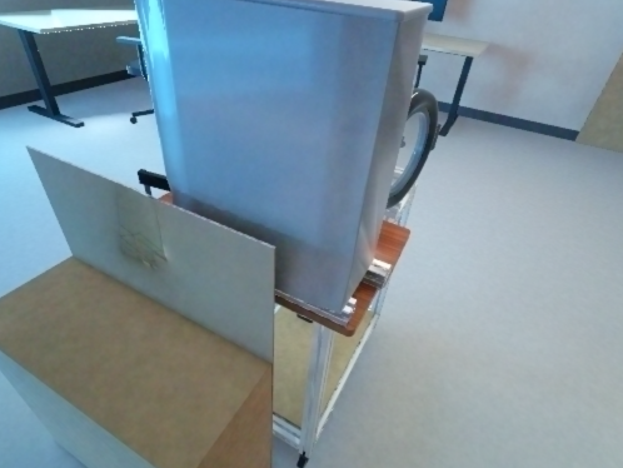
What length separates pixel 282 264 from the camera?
627 mm

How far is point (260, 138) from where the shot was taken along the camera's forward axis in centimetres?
51.7

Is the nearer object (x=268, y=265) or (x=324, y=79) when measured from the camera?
(x=324, y=79)

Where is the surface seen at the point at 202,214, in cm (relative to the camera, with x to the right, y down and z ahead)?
(-20.2, -3.6, 67.1)

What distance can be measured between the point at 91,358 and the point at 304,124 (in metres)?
0.638

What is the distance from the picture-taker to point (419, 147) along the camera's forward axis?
797mm

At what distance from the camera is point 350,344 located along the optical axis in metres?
1.343

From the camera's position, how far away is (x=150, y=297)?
865mm

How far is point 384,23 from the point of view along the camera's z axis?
379 millimetres

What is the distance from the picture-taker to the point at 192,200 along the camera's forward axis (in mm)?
665

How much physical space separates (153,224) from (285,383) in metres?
0.754

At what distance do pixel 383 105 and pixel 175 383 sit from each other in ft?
2.044

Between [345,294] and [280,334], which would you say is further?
[280,334]

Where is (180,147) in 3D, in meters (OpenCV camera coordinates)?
(-0.217, -0.144, 0.603)

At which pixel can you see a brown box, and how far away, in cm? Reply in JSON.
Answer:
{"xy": [98, 335], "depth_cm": 77.1}

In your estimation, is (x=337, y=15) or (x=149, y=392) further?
(x=149, y=392)

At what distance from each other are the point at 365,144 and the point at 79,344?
712 millimetres

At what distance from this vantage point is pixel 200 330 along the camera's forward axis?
0.800 metres
